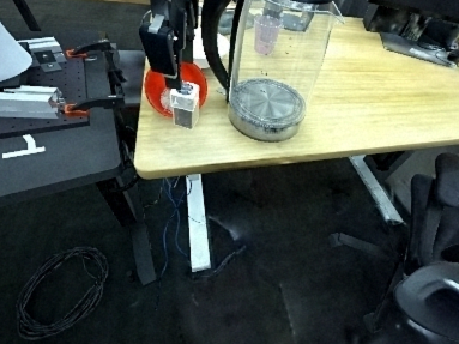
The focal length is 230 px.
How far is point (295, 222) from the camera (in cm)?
118.6
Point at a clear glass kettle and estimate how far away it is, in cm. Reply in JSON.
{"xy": [279, 79], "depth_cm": 33.3}
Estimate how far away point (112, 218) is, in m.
1.046
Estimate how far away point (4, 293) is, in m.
0.819
